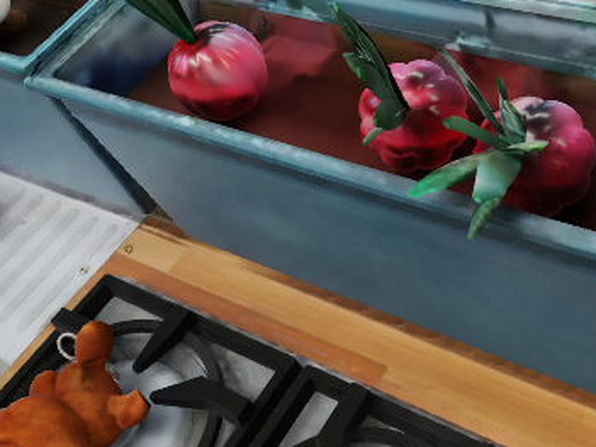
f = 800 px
Input: what is distance of the spot at <547, 359> to the camera
Output: It's about 0.301 meters away.
Input: Where along the depth axis is the toy root vegetable seen at <204, 72>, counting from the camera?
Output: Depth: 0.316 meters.
Input: Does the spot at <16, 424> fall at a range of less than 0.3 meters from the camera? (yes/no)
Output: No
